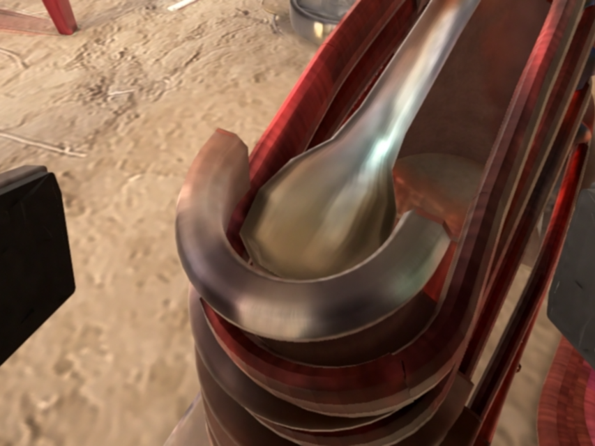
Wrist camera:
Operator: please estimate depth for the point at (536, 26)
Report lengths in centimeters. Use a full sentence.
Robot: The depth of the point at (536, 26) is 19.8cm.
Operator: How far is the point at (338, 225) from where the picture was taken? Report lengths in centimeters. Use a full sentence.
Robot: Seen from the camera, the point at (338, 225) lies at a depth of 8.3cm.
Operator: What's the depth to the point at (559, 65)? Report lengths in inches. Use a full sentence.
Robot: Looking through the camera, the point at (559, 65) is about 4.2in away.
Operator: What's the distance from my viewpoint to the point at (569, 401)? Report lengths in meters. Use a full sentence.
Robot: The point at (569, 401) lies at roughly 0.312m from the camera.
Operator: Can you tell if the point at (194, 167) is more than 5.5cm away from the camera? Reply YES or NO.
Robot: YES
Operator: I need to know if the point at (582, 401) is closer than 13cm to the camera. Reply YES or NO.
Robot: NO
